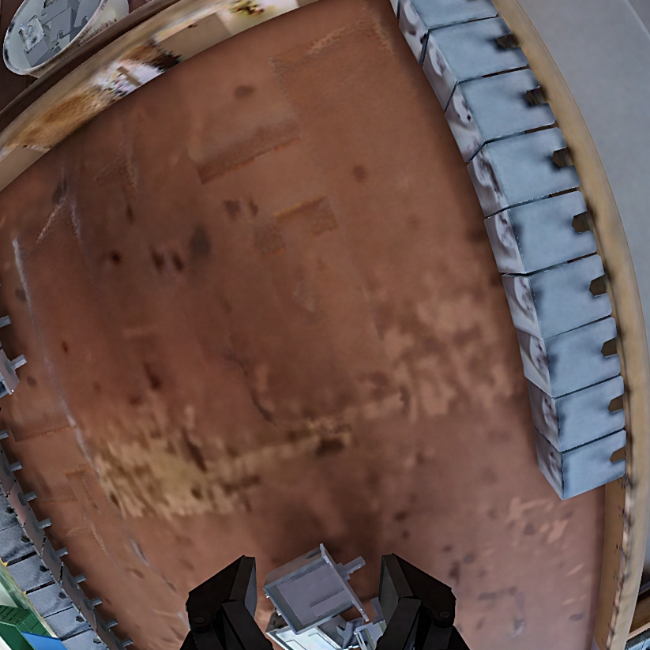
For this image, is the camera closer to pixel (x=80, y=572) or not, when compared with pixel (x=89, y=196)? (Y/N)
N.
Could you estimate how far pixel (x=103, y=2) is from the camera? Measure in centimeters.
19.5 centimeters.
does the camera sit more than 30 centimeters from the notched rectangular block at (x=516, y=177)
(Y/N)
N.
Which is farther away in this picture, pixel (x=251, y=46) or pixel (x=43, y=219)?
Pixel (x=43, y=219).
